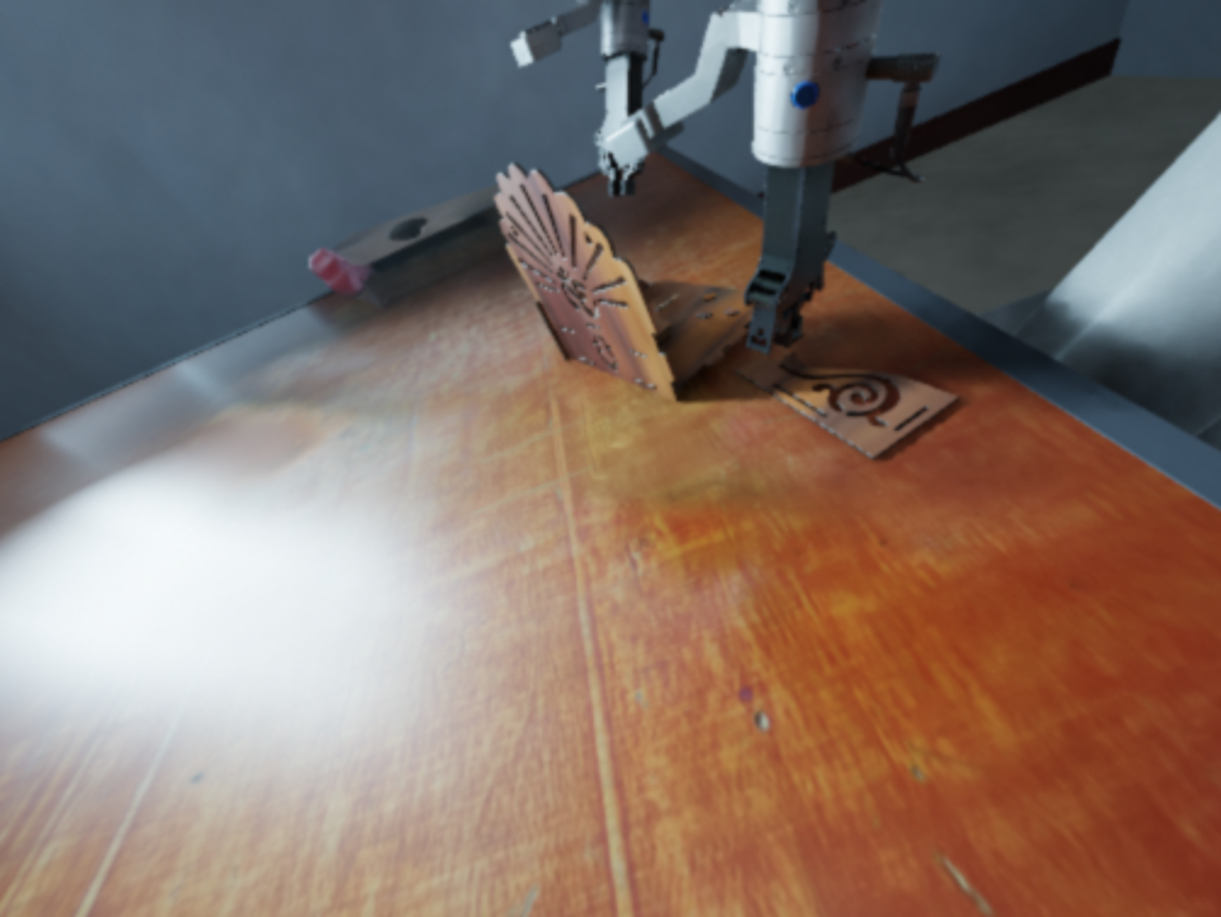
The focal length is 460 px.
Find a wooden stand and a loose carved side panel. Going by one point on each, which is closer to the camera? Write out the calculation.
Wooden stand: pixel (619, 314), depth ≈ 40.7 cm
Loose carved side panel: pixel (915, 395), depth ≈ 35.2 cm
Comparison: 35.2 < 40.7
Closer to the camera: loose carved side panel
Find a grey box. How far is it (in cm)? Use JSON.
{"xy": [443, 246], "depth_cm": 92.9}
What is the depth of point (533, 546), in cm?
37.7
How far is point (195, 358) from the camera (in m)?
1.221
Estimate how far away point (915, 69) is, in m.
0.213
